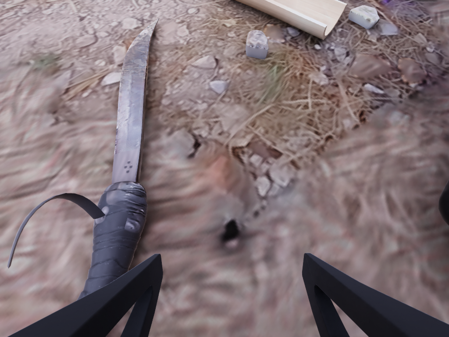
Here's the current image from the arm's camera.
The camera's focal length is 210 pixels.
TCP-closest the small grey stone near column 257, row 43 or the white stone near column 369, row 17 - the small grey stone
the machete near column 115, row 252 depth estimate - 17 centimeters
fingertips to the point at column 131, row 66 along approach axis - 23 centimeters
the point at column 127, row 66 position wrt fingertips - left: 14 centimeters, up: 13 centimeters, forward: 23 centimeters
L/R of the machete near column 115, row 252 w.r.t. gripper - left
the point at column 130, row 117 depth (from camera) - 25 centimeters
